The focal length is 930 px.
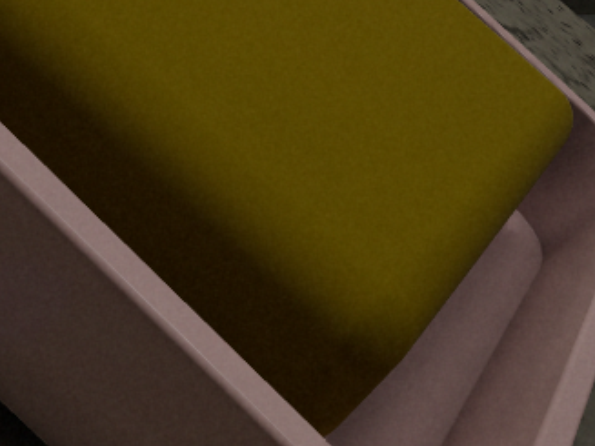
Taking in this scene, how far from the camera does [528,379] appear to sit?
5.25 inches

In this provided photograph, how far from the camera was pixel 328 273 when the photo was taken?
4.34 inches

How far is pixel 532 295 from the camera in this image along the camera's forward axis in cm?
18.0

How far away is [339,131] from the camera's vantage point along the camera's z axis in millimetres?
129

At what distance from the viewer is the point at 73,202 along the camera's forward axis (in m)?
0.093

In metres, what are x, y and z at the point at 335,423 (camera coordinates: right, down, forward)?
(0.005, 0.026, 0.121)

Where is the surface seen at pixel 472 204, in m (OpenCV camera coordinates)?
(0.026, -0.003, 0.135)

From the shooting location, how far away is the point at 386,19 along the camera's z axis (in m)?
0.161

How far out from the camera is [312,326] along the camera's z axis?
0.362 ft

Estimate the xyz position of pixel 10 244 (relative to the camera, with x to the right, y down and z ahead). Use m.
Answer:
(-0.029, 0.002, 0.096)

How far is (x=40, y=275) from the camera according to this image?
0.313ft

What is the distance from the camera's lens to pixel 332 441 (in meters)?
0.132
